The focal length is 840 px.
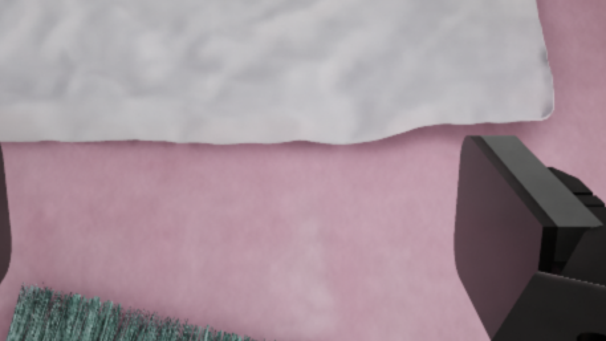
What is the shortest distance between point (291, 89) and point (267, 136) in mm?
22

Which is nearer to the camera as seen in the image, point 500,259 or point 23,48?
point 500,259

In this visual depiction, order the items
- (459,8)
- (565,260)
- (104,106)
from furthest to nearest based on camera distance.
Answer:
(459,8) > (104,106) > (565,260)

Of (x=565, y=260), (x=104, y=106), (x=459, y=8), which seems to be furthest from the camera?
(x=459, y=8)

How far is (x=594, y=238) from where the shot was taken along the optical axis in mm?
85

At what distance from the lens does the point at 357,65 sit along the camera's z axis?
1.180 ft

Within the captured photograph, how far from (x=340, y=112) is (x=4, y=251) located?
23.2cm

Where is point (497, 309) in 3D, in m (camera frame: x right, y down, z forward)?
(0.024, 0.017, 0.107)

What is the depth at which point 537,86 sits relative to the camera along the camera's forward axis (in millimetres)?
343

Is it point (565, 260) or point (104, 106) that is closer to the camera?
point (565, 260)

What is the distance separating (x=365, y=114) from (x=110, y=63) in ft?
0.362

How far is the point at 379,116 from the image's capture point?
344 millimetres

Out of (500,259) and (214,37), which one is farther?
(214,37)

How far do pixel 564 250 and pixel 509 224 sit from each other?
1.1 cm

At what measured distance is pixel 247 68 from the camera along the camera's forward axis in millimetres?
357

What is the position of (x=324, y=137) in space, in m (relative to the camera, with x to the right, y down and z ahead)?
(0.009, -0.013, 0.344)

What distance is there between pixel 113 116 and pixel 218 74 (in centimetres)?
4.7

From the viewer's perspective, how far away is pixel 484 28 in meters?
0.362

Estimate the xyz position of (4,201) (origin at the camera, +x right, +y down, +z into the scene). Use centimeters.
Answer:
(-4.5, 0.5, 12.5)

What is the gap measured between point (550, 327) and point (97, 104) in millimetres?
303

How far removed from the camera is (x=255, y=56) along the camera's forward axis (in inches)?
14.14

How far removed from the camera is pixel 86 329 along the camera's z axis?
30.4 centimetres

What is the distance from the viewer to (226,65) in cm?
35.6
